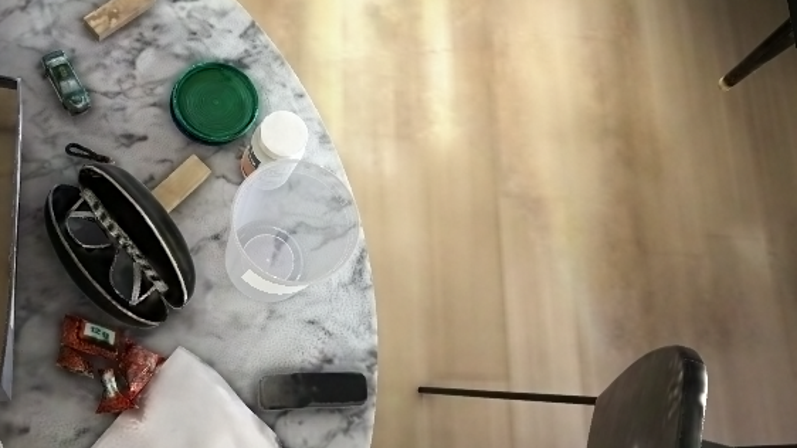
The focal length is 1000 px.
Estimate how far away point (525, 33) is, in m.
2.101
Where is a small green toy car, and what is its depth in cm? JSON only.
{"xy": [64, 87], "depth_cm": 99.8}
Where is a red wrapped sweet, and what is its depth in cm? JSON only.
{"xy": [108, 380], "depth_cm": 90.9}
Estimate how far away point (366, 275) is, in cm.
103.2
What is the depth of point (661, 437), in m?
1.056
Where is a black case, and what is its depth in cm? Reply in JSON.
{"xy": [176, 264], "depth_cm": 91.2}
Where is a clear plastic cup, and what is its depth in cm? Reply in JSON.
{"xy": [272, 231], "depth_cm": 101.8}
